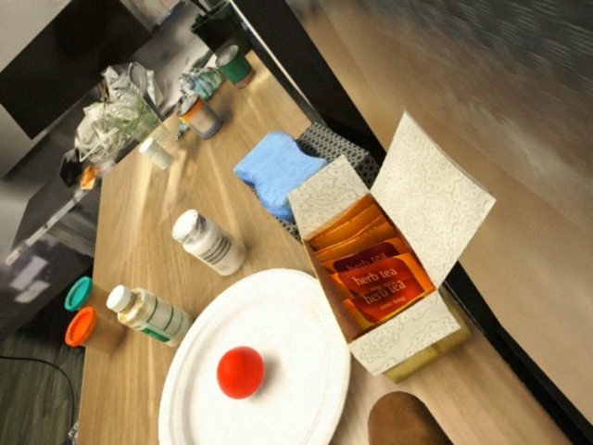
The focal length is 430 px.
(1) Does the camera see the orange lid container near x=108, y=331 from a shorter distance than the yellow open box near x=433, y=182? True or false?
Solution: false
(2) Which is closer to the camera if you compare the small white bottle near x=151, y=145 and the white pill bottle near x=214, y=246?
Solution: white pill bottle
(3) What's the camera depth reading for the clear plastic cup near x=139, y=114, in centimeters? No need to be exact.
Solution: 81
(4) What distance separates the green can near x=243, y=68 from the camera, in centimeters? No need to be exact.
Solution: 78
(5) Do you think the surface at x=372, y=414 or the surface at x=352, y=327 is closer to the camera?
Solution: surface at x=372, y=414
